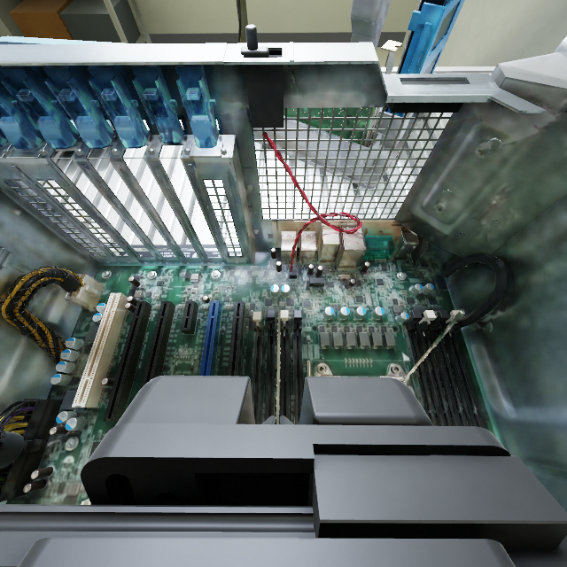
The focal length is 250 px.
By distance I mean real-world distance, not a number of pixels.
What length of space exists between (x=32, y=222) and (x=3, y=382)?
0.11 metres

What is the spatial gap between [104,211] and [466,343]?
15.42 inches

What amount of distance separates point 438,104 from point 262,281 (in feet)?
0.55

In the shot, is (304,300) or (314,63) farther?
(304,300)

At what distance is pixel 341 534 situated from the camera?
0.03m

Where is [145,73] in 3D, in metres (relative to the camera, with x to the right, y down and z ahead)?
(-0.064, -0.097, 0.118)

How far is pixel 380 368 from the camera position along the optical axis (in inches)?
7.74

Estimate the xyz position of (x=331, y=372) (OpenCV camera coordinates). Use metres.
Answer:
(0.037, 0.068, 0.195)

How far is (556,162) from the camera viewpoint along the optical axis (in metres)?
0.13

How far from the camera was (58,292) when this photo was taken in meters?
0.20

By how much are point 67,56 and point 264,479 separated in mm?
170

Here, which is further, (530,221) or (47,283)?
(47,283)

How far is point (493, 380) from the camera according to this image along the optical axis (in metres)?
0.18

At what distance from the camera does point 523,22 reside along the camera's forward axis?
39.98 inches

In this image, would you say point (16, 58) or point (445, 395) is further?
point (445, 395)

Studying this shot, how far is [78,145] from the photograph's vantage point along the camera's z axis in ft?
0.48

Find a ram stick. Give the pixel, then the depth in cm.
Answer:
[278,380], 14.1 cm

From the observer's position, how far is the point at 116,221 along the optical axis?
29.1cm
